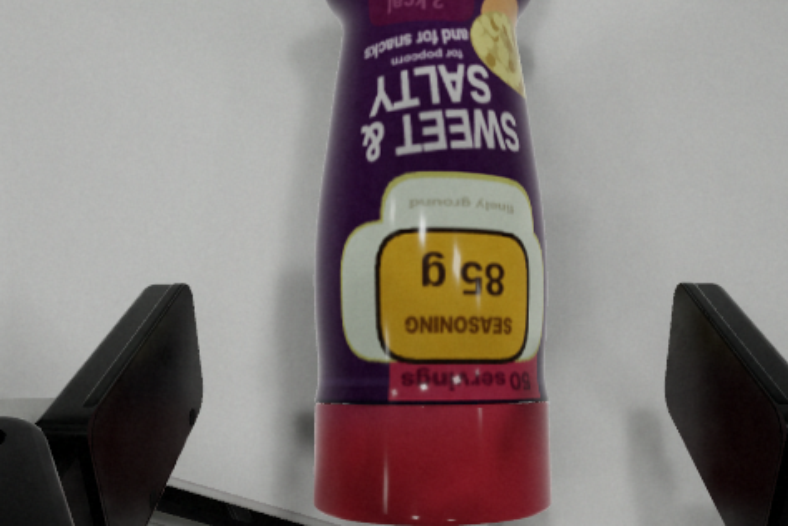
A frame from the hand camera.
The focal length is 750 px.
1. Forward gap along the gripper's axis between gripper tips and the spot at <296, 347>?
~52 millimetres
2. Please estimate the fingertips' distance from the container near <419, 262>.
~16 millimetres
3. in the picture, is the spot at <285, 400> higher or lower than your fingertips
lower
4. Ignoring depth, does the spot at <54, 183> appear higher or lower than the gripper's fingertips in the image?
higher
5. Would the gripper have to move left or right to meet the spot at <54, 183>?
left
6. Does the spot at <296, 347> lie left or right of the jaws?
left
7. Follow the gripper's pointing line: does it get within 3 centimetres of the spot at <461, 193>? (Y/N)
Y
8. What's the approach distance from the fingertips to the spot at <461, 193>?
~23 millimetres
